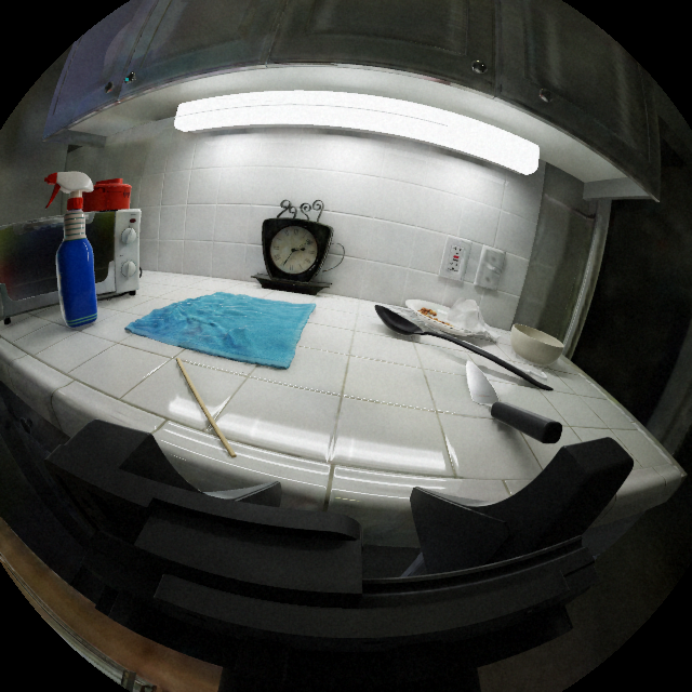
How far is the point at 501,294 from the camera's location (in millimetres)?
702

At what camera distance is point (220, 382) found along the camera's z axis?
288 millimetres

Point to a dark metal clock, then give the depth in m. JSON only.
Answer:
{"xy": [294, 248], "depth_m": 0.661}

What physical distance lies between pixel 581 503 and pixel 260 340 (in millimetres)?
405

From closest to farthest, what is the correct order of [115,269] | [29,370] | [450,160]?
[29,370], [115,269], [450,160]

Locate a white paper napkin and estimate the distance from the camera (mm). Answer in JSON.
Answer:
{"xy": [471, 322], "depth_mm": 563}

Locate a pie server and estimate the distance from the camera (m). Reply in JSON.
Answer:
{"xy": [483, 386], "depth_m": 0.367}

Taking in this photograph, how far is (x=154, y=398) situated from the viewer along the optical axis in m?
0.235

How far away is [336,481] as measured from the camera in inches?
7.63

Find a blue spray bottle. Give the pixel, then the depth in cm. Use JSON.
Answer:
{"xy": [71, 276], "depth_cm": 28.6}

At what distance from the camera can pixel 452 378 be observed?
38.9 centimetres

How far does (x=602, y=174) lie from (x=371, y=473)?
894 mm

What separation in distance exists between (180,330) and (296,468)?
1.032 feet

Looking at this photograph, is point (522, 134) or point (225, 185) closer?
point (522, 134)

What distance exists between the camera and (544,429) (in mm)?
202

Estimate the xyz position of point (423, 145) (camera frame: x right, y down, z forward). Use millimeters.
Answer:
(198, -514, 574)

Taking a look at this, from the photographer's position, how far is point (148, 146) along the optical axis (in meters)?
0.598

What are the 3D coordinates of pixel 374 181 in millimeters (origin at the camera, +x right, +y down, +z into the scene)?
(73, -418, 626)

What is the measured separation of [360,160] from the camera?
60.7 centimetres

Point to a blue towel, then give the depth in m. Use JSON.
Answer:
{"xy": [253, 332], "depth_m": 0.415}

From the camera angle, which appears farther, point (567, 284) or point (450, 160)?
point (567, 284)

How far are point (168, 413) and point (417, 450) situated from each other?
0.236m
